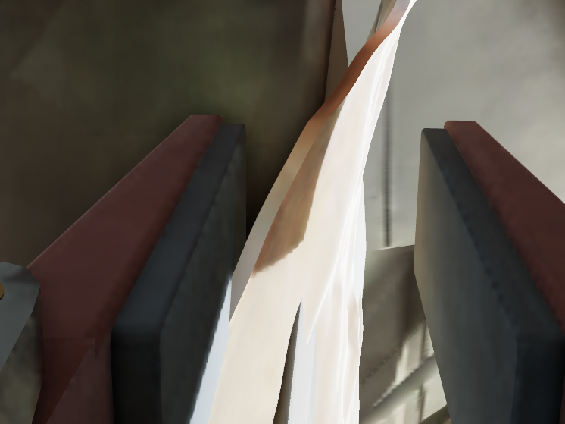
Judging from the image, how far is point (x=322, y=273) from point (x=14, y=344)? Use cm.
8.9 cm

How far from the camera would you say point (x=34, y=262) is? Use cm.
6.3 cm

Point (x=14, y=344) closer than point (x=154, y=201)? (yes/no)
Yes

What's the depth of point (x=266, y=366) in this frame? Use cm.
10.9 cm

